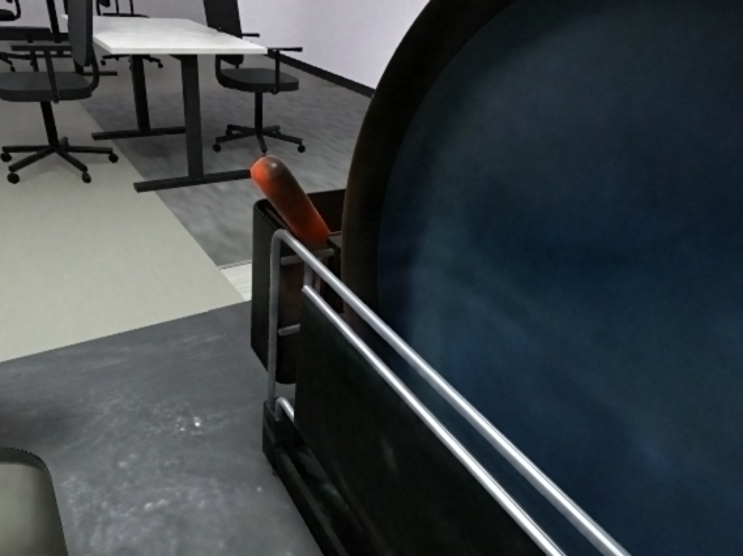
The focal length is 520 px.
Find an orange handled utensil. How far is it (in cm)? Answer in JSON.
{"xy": [285, 200], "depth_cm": 23.1}
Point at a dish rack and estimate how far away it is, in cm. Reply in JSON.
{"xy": [363, 431], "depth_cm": 20.7}
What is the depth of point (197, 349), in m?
0.426
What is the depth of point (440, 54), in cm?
16.2
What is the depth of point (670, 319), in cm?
12.9
